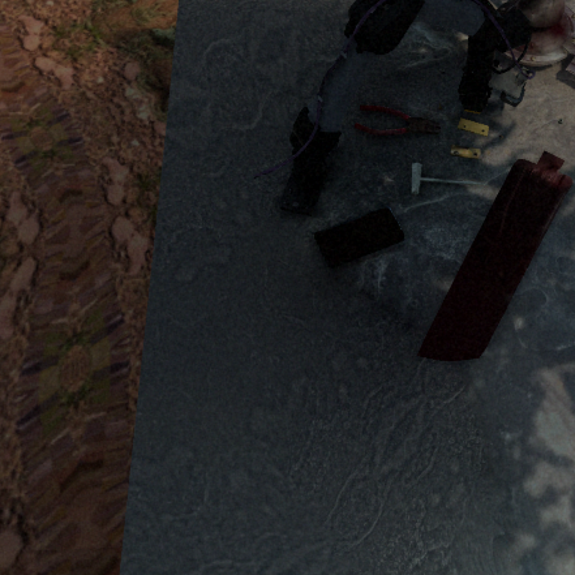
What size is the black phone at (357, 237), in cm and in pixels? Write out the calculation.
Physical size ≈ 16.5 cm
Edges: (320, 251), (397, 222)
Size in pixels = √((397 − 320)² + (251 − 222)²) = 82 px
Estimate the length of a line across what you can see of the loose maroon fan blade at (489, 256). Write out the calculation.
Physical size ≈ 11.9 cm
Edges: (470, 247), (524, 275)
Size in pixels = √((524 − 470)² + (275 − 247)²) = 61 px
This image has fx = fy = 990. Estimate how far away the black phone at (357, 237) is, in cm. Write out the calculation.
Distance from the camera = focal length × physical size / size in pixels = 990 × 16.5 / 82 = 199.2 cm
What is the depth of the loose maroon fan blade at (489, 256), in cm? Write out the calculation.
Distance from the camera = focal length × physical size / size in pixels = 990 × 11.9 / 61 = 193.1 cm
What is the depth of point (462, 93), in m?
2.032
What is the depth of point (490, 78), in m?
2.034
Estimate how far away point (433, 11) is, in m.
1.789
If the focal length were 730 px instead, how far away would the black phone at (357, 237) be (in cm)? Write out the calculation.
Distance from the camera = focal length × physical size / size in pixels = 730 × 16.5 / 82 = 146.9 cm
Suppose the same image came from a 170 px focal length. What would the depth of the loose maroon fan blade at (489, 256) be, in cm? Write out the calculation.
Distance from the camera = focal length × physical size / size in pixels = 170 × 11.9 / 61 = 33.2 cm
